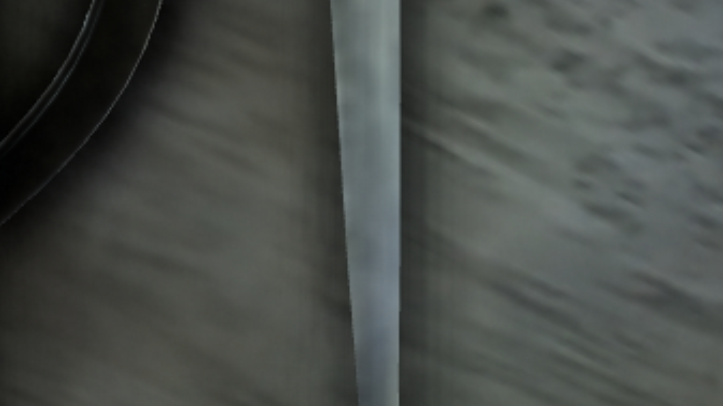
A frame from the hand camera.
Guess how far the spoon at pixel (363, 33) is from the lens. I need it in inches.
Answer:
4.0in or so.
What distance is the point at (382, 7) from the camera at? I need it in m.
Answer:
0.103m or so.
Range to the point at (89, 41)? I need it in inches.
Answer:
Estimated at 4.1in.
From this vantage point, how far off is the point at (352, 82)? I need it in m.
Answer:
Estimated at 0.103m.
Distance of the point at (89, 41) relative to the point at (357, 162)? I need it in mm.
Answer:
About 30mm, straight-line.
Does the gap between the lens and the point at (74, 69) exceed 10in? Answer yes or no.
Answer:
no
